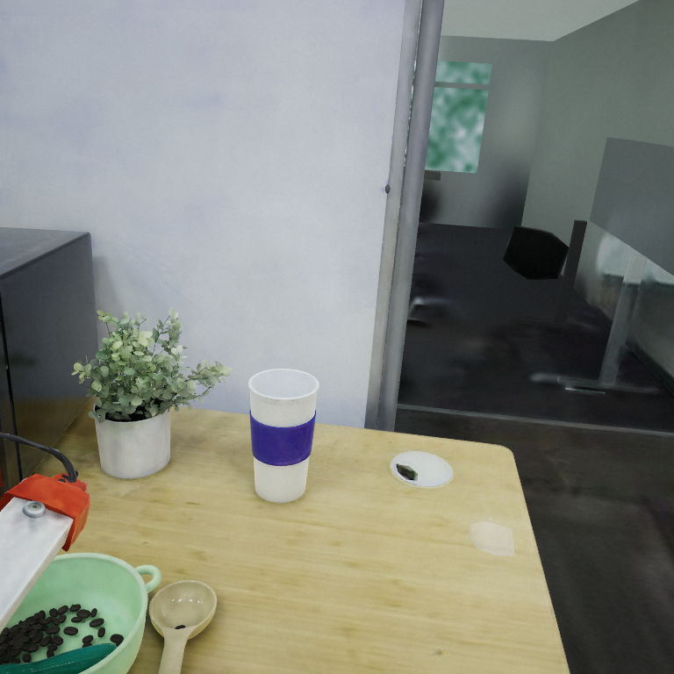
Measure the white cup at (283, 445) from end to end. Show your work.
Real size ≈ 17.6 cm
Edge pixels: (283, 368), (283, 502)
Size in the image = 502 - 368 = 134 px
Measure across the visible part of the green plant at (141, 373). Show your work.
Real size ≈ 18.8 cm
Edge pixels: (97, 437), (178, 321)
Size in the image = √((178 - 97)² + (437 - 321)²) = 141 px
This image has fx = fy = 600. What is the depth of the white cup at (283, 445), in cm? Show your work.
Distance from the camera = focal length × real size / size in the image = 600 × 17.6 / 134 = 78.8 cm
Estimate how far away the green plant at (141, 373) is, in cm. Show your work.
Distance from the camera = focal length × real size / size in the image = 600 × 18.8 / 141 = 80.0 cm
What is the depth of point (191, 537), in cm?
71.4
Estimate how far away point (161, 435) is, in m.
0.816
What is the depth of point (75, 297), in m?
0.897
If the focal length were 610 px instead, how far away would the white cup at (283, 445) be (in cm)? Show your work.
Distance from the camera = focal length × real size / size in the image = 610 × 17.6 / 134 = 80.1 cm
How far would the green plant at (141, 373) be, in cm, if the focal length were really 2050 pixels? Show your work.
Distance from the camera = focal length × real size / size in the image = 2050 × 18.8 / 141 = 273.3 cm
